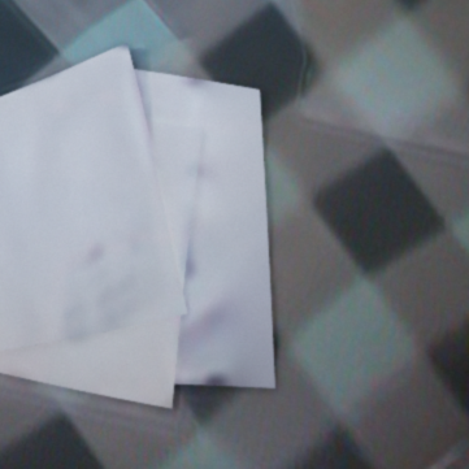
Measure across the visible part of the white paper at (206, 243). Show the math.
Physical size ≈ 32.9 cm
Endpoints: (197, 79), (215, 385)
Apparent size = √((215 - 197)² + (385 - 79)²) = 307 px
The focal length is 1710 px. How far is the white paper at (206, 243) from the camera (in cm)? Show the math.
Depth = focal length · physical size / apparent size = 1710 · 32.9 / 307 = 183.3 cm
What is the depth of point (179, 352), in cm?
179.5
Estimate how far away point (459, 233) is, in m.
1.800
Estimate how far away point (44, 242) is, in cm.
183.3
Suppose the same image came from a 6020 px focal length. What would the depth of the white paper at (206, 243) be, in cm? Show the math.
Depth = focal length · physical size / apparent size = 6020 · 32.9 / 307 = 645.1 cm
